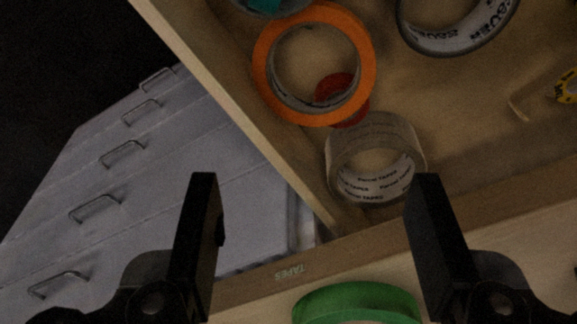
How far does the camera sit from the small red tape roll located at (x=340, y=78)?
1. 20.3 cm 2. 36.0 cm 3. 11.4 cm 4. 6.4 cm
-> 2.
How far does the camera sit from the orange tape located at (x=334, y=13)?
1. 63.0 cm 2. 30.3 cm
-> 2.
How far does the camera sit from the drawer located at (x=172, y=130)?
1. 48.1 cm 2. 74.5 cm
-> 2.
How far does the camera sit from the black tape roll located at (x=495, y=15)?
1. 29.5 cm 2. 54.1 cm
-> 1.
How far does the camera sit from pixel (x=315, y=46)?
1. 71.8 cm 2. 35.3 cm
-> 2.
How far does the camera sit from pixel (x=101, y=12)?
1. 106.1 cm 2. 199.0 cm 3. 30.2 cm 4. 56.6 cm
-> 1.
